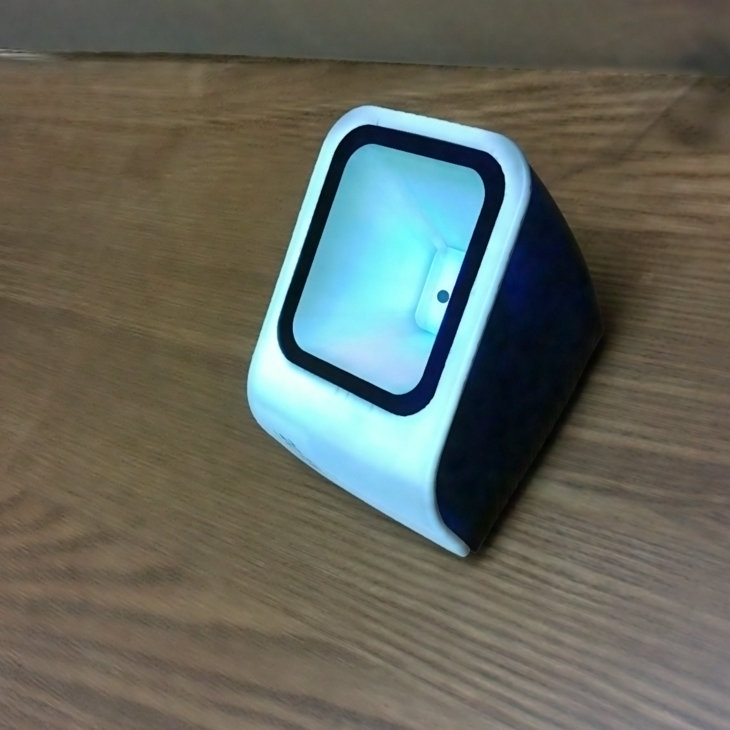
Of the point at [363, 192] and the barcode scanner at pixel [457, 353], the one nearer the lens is the barcode scanner at pixel [457, 353].
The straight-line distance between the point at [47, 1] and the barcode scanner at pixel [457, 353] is 0.438m.
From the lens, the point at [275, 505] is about 0.393m away.
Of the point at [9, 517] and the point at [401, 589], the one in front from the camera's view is the point at [401, 589].
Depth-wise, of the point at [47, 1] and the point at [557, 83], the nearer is the point at [557, 83].
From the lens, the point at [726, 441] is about 0.313m away.
